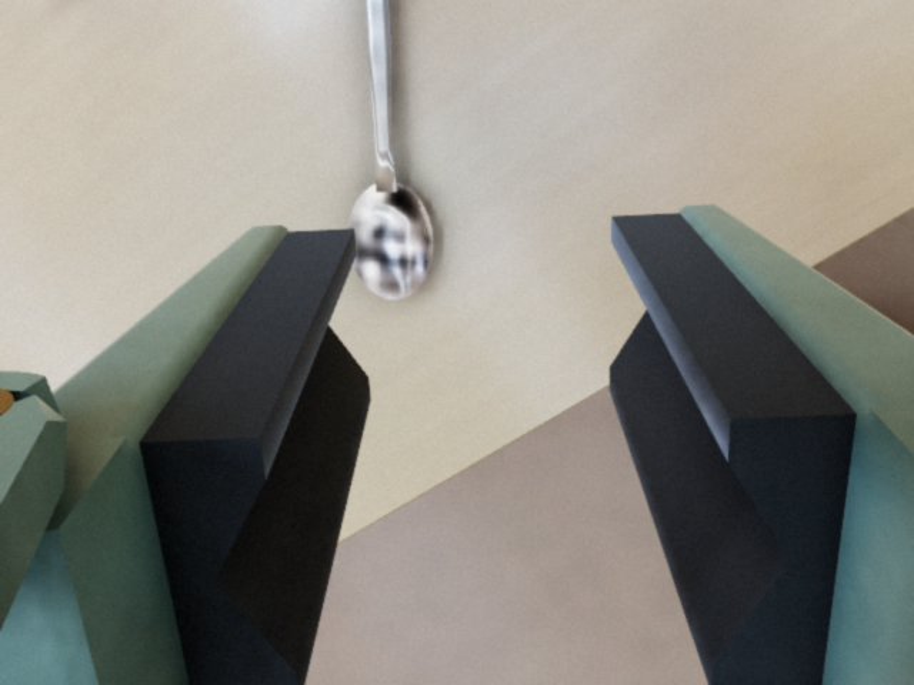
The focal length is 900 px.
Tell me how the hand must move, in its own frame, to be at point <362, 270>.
3.6 centimeters to the left, then 5.2 centimeters down, then 18.1 centimeters forward
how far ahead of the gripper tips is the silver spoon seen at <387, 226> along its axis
18.5 centimeters
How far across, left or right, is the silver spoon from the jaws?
2.8 centimeters to the left
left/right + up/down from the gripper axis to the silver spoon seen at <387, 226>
2.8 centimeters to the left, then 3.9 centimeters down
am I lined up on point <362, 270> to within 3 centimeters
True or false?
False
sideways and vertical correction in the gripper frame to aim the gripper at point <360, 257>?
3.7 centimeters to the left, then 4.8 centimeters down
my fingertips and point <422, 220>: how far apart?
18.6 centimeters
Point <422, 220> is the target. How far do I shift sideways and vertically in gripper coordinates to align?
1.7 centimeters to the left, then 3.6 centimeters down
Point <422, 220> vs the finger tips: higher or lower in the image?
Higher
